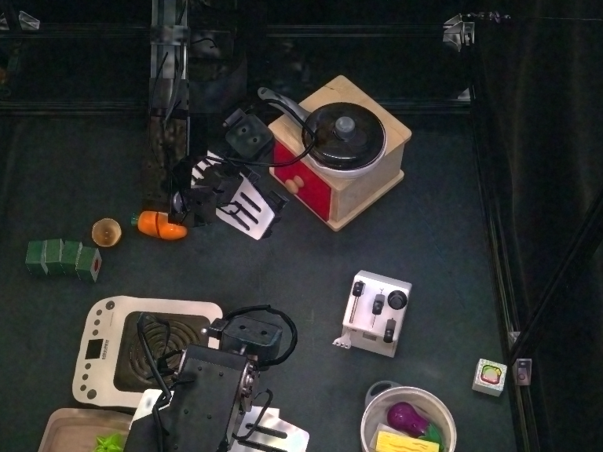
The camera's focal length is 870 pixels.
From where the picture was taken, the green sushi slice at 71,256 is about 1195 mm away.
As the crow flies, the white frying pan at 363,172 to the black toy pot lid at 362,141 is 42 mm.
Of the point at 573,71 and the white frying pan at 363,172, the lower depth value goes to the point at 573,71.
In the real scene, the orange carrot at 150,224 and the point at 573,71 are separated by 602 mm, point to point.
